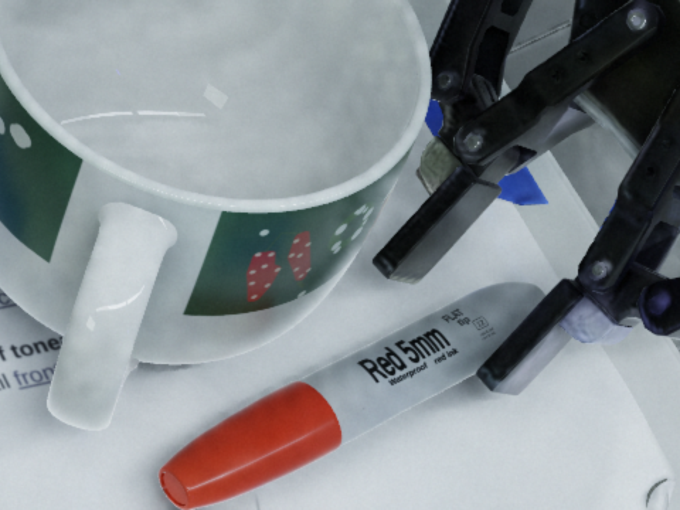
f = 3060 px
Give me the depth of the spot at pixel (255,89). 34.0 in
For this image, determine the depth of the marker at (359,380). 32.3 in
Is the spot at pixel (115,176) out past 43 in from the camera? no
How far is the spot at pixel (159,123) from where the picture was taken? 34.2 in
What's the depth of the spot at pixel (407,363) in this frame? 32.7 in
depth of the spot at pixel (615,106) 32.1 in
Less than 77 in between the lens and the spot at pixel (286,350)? yes
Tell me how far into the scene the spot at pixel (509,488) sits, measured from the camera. 32.9 in
